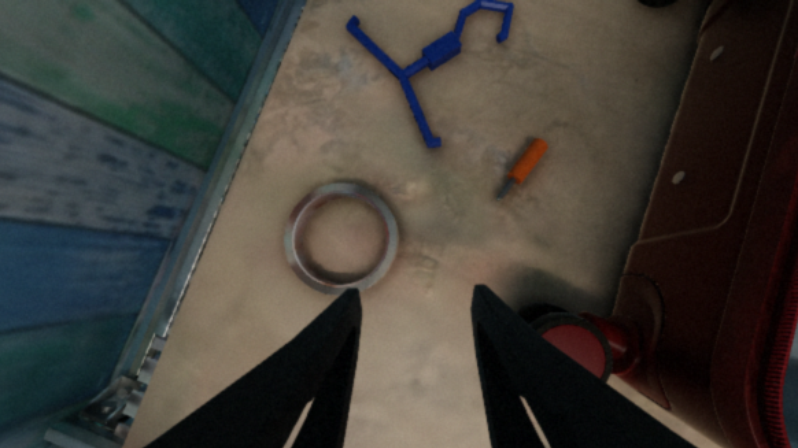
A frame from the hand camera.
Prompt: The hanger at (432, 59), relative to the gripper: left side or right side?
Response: Right.

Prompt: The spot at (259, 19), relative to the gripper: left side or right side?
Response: Left.

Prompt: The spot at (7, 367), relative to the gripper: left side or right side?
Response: Left.

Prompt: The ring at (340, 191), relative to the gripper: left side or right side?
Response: Left.

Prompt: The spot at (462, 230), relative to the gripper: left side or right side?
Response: Right.

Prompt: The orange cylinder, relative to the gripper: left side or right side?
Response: Right.

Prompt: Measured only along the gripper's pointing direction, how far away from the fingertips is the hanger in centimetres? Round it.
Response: About 21 cm.

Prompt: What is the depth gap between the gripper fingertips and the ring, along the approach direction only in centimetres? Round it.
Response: About 13 cm.

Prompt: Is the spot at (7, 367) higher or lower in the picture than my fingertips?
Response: Lower.

